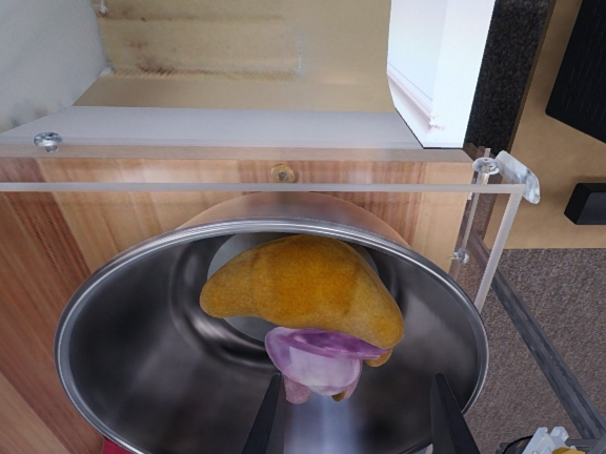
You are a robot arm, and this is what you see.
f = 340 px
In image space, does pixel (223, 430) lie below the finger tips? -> Yep.
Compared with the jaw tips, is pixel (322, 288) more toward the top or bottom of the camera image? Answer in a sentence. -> Pixel (322, 288) is nearer the top of the camera image than the jaw tips.
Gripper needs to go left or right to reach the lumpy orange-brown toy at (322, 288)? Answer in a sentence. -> The answer is left.
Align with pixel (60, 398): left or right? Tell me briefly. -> Left, judging by the image.
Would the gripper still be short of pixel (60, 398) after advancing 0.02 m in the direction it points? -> Yep
